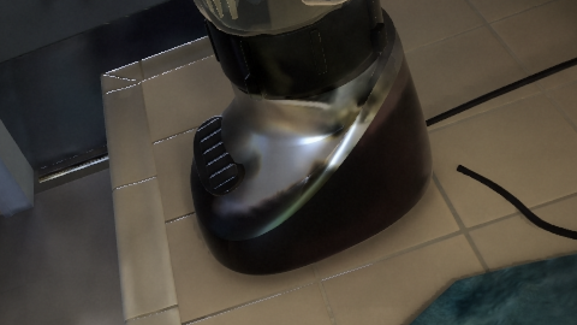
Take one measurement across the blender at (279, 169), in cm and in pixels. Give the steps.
Real size ≈ 18.0 cm
Endpoints: (194, 212), (419, 101)
Size in the image = sqrt((419 - 194)^2 + (212 - 101)^2) = 251 px
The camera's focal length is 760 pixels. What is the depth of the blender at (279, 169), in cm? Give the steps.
Depth = focal length * real size / size in the image = 760 * 18.0 / 251 = 54.5 cm
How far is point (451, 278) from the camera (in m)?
0.522
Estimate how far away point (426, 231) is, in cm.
55.6
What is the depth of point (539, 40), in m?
0.656
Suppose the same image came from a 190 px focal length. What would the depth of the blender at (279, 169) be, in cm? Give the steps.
Depth = focal length * real size / size in the image = 190 * 18.0 / 251 = 13.6 cm
